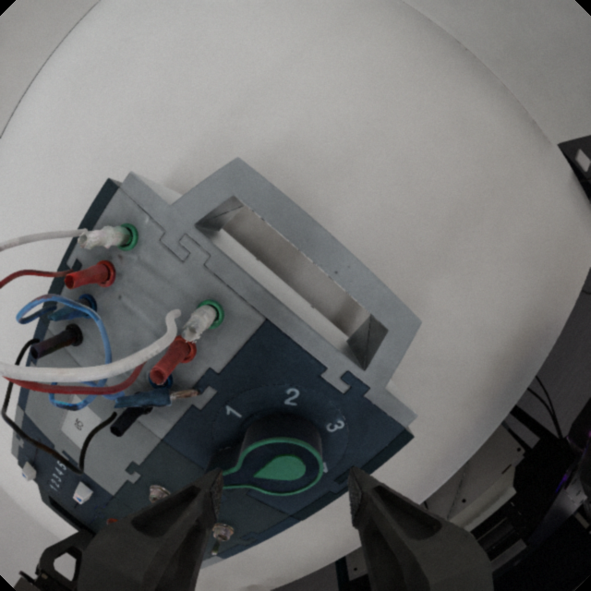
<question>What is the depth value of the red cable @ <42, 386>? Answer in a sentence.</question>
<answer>From the viewpoint of this photo, the red cable @ <42, 386> is 5.0 centimeters away.</answer>
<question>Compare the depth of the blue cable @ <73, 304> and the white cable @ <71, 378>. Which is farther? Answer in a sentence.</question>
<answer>Of the blue cable @ <73, 304> and the white cable @ <71, 378>, the one with the larger depth is the blue cable.</answer>
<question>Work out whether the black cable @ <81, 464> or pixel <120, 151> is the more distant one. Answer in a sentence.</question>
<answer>Given the black cable @ <81, 464> and pixel <120, 151>, the farther one from the lens is pixel <120, 151>.</answer>
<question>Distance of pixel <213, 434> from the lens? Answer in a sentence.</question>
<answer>Seen from the camera, pixel <213, 434> lies at a depth of 13.6 centimeters.</answer>
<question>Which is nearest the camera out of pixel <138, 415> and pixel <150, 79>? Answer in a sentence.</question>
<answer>Of pixel <138, 415> and pixel <150, 79>, nearest the camera position is pixel <138, 415>.</answer>
